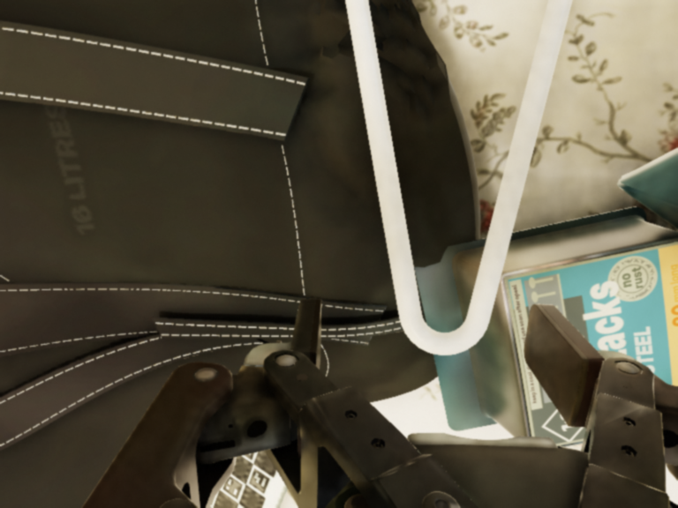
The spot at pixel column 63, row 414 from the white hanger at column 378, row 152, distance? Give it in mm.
217 mm
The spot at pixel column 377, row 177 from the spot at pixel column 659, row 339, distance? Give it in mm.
137 mm
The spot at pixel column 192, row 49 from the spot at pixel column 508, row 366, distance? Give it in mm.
200 mm
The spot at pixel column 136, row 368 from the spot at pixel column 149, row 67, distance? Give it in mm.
152 mm
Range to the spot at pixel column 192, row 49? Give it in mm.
220 mm
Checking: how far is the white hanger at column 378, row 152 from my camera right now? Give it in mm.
181 mm
